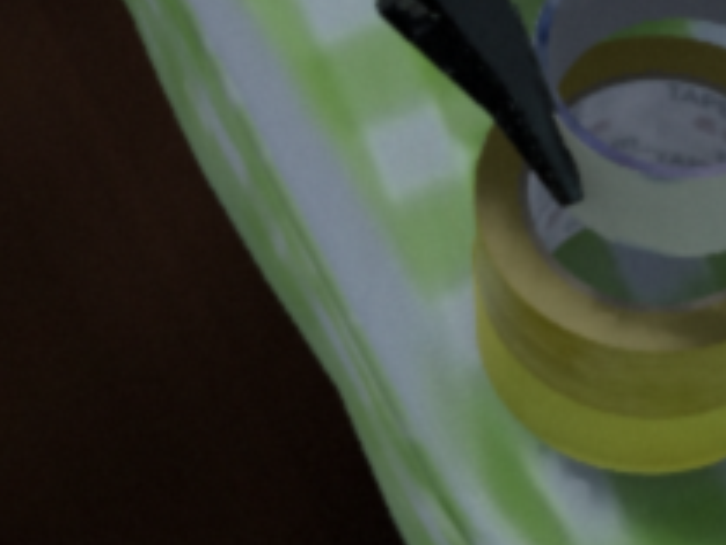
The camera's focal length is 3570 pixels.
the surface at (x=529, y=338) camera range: 1042mm
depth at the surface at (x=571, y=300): 1025mm
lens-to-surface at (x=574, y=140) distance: 972mm
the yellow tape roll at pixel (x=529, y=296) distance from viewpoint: 1026mm
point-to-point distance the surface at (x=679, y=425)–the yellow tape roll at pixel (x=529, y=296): 71mm
